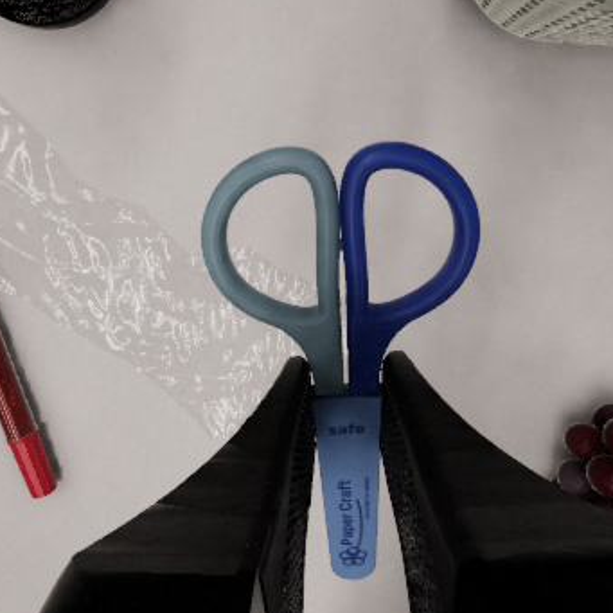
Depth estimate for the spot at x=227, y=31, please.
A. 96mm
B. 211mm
B. 211mm
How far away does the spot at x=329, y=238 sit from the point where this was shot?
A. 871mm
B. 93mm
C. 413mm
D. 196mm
B. 93mm
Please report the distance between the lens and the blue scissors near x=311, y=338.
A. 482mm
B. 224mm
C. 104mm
C. 104mm
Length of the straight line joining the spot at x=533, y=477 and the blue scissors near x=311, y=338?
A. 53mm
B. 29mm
A. 53mm
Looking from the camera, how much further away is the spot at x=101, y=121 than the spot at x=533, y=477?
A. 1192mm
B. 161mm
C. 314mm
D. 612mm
B. 161mm
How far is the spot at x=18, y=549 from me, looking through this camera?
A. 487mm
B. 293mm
B. 293mm
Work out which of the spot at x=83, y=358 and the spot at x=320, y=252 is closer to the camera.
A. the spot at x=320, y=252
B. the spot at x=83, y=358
A. the spot at x=320, y=252
